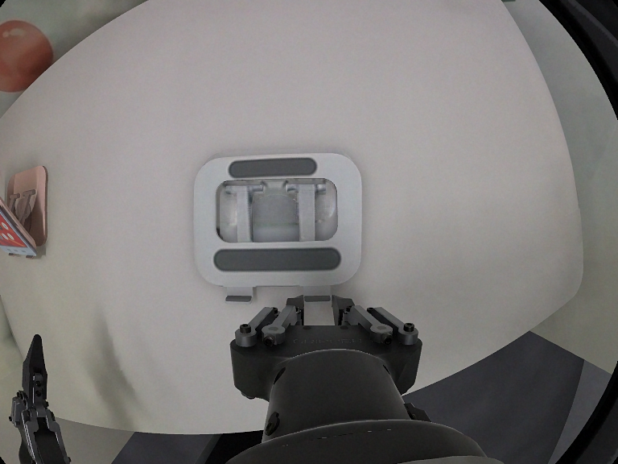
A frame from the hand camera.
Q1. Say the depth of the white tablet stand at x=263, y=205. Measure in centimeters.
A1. 23.6 centimeters

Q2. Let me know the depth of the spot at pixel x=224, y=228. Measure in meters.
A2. 0.238 meters

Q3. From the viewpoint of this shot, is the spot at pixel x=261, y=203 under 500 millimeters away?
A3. yes

